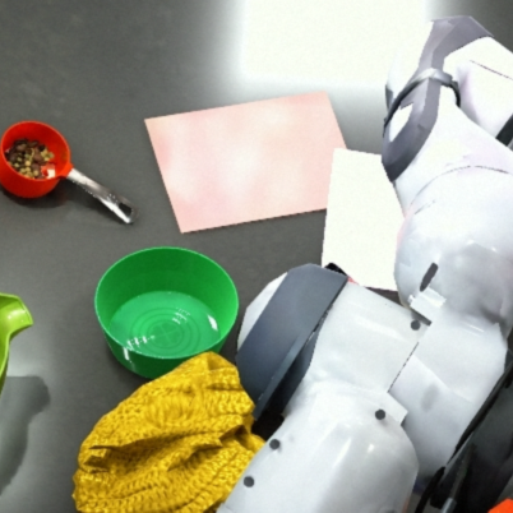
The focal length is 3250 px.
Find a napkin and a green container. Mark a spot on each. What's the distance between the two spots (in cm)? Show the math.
Napkin: pixel (229, 156), depth ≈ 287.6 cm
Green container: pixel (149, 314), depth ≈ 275.2 cm
Difference across the image ≈ 15.0 cm
Depth difference = 287.6 - 275.2 = 12.4 cm
Straight-line distance = √(difference across the image² + depth difference²) = √(15.0² + 12.4²) = 19.5 cm
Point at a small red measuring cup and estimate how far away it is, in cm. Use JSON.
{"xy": [28, 184], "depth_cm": 280.6}
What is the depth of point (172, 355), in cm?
272.4
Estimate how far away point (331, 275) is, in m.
2.205
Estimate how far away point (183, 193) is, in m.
2.845
